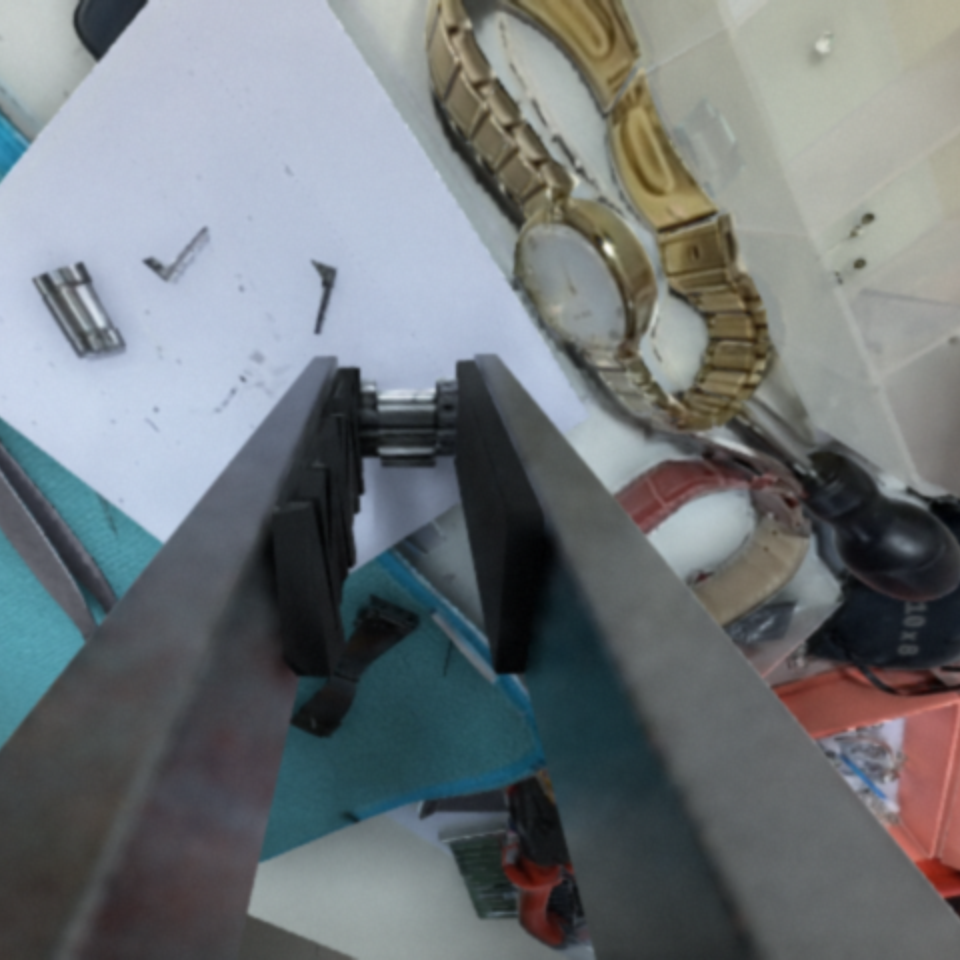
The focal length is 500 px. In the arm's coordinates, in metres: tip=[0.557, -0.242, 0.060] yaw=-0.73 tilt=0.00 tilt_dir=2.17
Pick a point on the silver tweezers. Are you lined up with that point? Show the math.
Silver tweezers: pixel (21, 523)
Where the gripper would land: (407, 355)
Offset right in the image ≈ -0.106 m
Offset up in the image ≈ -0.044 m
Image right, in the arm's axes = (cos(yaw), sin(yaw)) = (cos(-0.73), sin(-0.73)) = (0.745, -0.667)
Image up, in the arm's axes = (-sin(yaw), cos(yaw)) = (0.667, 0.745)
Move = offset right * image right + offset up * image up = -0.106 * (0.745, -0.667) + (-0.044) * (0.667, 0.745) = (-0.108, 0.038) m
Goal = tip + move = (0.557, -0.242) + (-0.108, 0.038) = (0.449, -0.204) m
Distance to move = sqrt((-0.108)^2 + 0.038^2) = 0.114 m
Lined up (within 0.02 m)? 0.114 >= 0.02, so no
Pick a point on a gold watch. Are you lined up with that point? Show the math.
Gold watch: pixel (575, 279)
Where the gripper would land: (407, 355)
Offset right in the image ≈ 0.036 m
Offset up in the image ≈ 0.017 m
Image right, in the arm's axes = (cos(yaw), sin(yaw)) = (cos(-0.73), sin(-0.73)) = (0.745, -0.667)
Image up, in the arm's axes = (-sin(yaw), cos(yaw)) = (0.667, 0.745)
Move = offset right * image right + offset up * image up = 0.036 * (0.745, -0.667) + 0.017 * (0.667, 0.745) = (0.038, -0.011) m
Goal = tip + move = (0.557, -0.242) + (0.038, -0.011) = (0.595, -0.253) m
Distance to move = sqrt(0.038^2 + (-0.011)^2) = 0.040 m
Lined up (within 0.02 m)? 0.040 >= 0.02, so no
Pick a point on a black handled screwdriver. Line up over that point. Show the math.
Black handled screwdriver: pixel (871, 523)
Where the gripper would land: (407, 355)
Offset right in the image ≈ 0.133 m
Offset up in the image ≈ -0.049 m
Image right, in the arm's axes = (cos(yaw), sin(yaw)) = (cos(-0.73), sin(-0.73)) = (0.745, -0.667)
Image up, in the arm's axes = (-sin(yaw), cos(yaw)) = (0.667, 0.745)
Move = offset right * image right + offset up * image up = 0.133 * (0.745, -0.667) + (-0.049) * (0.667, 0.745) = (0.066, -0.125) m
Goal = tip + move = (0.557, -0.242) + (0.066, -0.125) = (0.623, -0.367) m
Distance to move = sqrt(0.066^2 + (-0.125)^2) = 0.141 m
Lined up before moving (within 0.02 m)? 0.141 >= 0.02, so no
